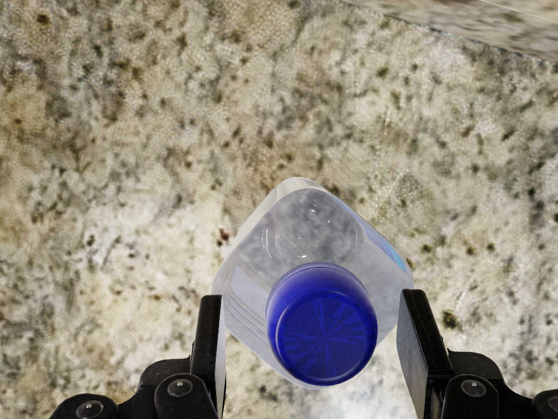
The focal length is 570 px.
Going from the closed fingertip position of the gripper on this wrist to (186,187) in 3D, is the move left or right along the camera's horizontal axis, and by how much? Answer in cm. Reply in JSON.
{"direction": "left", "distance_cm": 6.3}

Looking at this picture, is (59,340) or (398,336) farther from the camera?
(59,340)

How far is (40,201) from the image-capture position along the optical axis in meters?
0.328

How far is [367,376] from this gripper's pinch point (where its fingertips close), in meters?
0.175

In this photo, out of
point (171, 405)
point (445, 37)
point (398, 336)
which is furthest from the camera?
point (445, 37)

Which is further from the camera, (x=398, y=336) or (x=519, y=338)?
(x=519, y=338)

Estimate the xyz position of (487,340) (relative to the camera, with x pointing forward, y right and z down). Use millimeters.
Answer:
(336, 122, 77)

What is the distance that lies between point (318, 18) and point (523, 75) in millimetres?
120

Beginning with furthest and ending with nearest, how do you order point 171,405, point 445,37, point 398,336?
point 445,37, point 398,336, point 171,405

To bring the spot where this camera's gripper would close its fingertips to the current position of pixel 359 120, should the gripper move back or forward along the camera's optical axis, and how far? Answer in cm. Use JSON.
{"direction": "forward", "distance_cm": 14.3}

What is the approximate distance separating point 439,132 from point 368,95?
1.81 inches

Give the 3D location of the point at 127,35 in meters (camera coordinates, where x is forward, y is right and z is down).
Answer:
(0.320, -0.085, -0.097)

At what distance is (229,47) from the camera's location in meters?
0.321

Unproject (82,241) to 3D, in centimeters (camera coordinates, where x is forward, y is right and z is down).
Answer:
(33.0, -11.4, 1.9)

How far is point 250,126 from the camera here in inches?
12.78

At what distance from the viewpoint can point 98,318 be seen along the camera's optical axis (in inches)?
13.17

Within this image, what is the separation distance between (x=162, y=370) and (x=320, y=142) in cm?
20.4

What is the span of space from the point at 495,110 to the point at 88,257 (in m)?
0.247

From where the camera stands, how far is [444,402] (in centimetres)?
13.0

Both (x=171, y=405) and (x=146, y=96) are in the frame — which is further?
(x=146, y=96)

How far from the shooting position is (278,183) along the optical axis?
32.8 cm

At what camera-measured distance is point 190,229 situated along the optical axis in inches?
12.99

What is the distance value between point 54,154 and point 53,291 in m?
0.079

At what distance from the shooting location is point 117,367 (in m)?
0.337

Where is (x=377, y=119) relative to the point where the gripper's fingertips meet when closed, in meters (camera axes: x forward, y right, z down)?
(0.143, 0.045, -0.084)

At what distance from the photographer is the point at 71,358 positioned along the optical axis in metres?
0.337

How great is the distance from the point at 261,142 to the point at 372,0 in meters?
0.096
